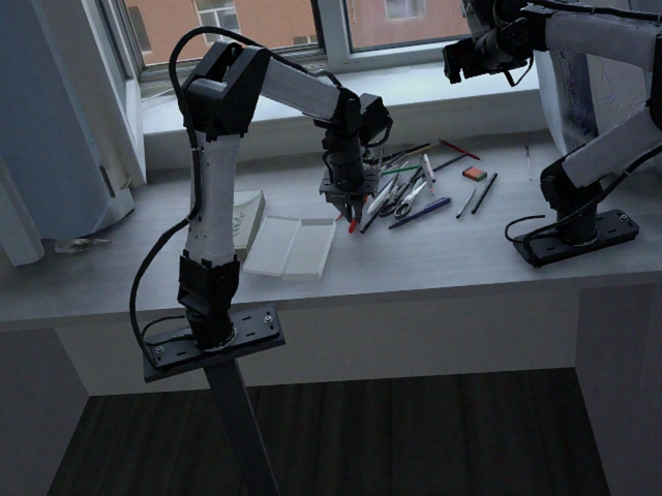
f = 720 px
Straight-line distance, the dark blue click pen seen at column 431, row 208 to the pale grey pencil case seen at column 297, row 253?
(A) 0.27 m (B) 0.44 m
A
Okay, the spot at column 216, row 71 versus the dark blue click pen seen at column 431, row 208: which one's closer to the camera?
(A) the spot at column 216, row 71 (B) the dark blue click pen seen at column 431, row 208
A
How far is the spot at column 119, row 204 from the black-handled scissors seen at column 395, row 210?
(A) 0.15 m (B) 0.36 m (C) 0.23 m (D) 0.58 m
D
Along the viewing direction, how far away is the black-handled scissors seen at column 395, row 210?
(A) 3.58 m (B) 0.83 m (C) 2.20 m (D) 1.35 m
D
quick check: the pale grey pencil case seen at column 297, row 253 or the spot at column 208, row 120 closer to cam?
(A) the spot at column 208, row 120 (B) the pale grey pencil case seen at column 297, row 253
A
